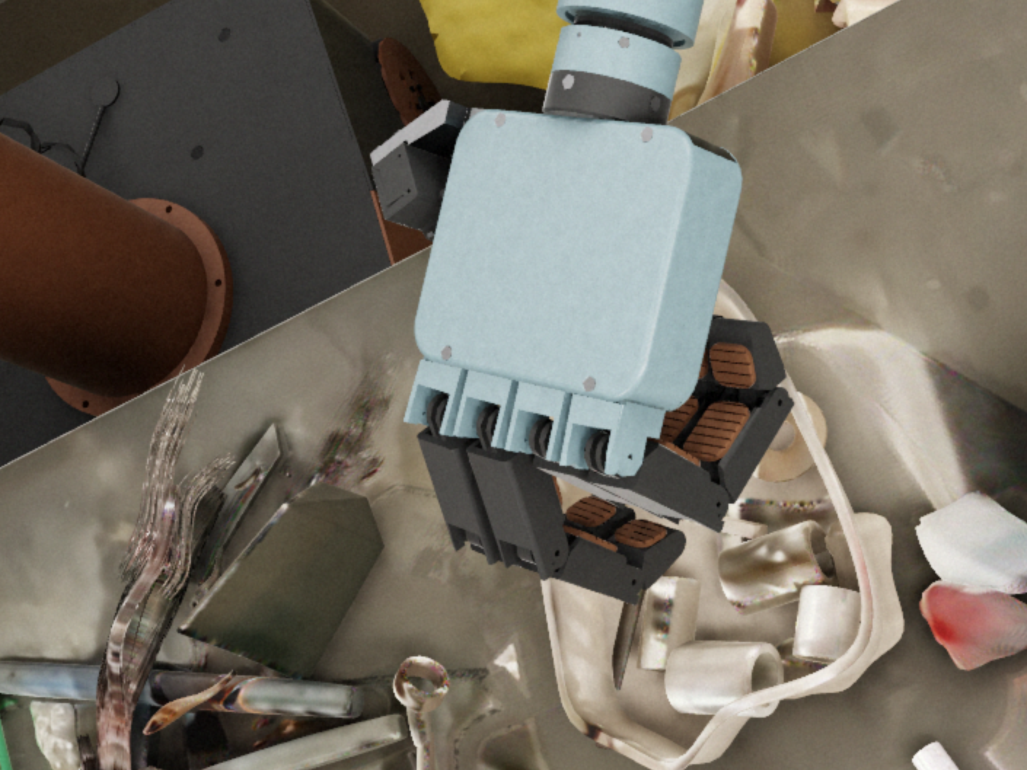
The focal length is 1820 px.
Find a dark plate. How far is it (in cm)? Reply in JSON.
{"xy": [297, 550], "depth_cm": 74.4}
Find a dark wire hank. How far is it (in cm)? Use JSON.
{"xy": [114, 709], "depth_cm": 78.6}
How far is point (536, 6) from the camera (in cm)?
154.5
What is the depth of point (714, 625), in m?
0.74
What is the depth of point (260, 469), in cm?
80.3
